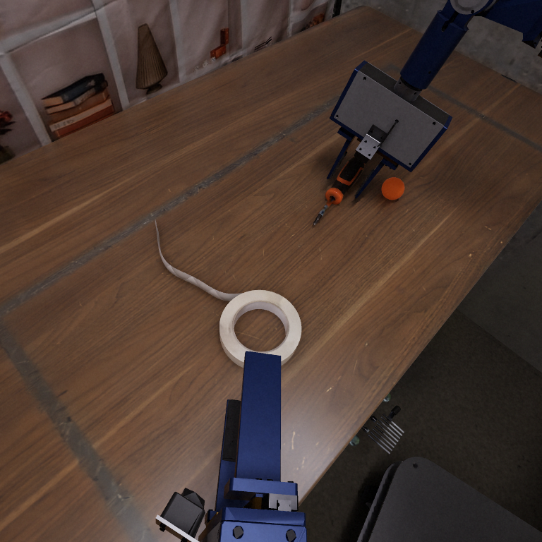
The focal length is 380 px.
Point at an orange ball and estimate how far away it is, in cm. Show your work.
Location: (396, 190)
Opposite edges: (393, 177), (393, 199)
Apparent size = 199 − 177 = 22 px
True size ≈ 4.1 cm
Depth = focal length × true size ÷ apparent size = 380 × 4.1 ÷ 22 = 70.8 cm
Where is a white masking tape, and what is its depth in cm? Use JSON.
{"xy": [227, 322], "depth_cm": 53.7}
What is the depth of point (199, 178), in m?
0.713
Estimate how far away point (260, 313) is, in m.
0.576
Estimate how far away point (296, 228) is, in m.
0.672
